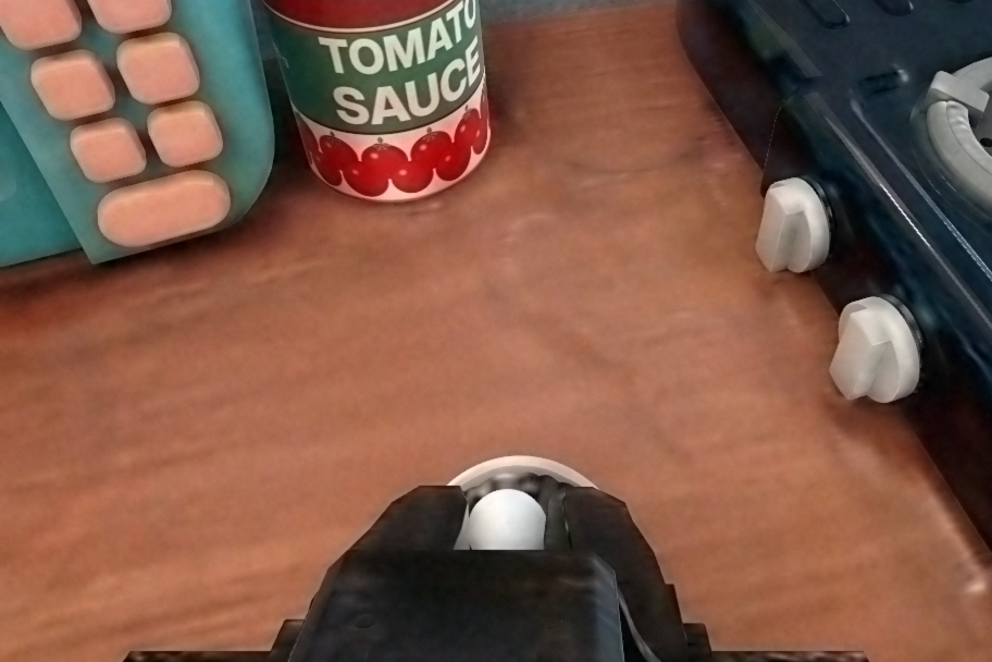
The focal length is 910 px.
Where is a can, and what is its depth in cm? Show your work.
Position in the image: (372, 14)
Endpoints: (273, 43), (480, 26)
Size in pixels = √((480 − 273)² + (43 − 26)²) = 208 px
True size ≈ 6.2 cm
Depth = focal length × true size / size in pixels = 910 × 6.2 / 208 = 27.1 cm
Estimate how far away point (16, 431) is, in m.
0.252
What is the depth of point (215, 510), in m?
0.236
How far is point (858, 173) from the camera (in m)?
0.253
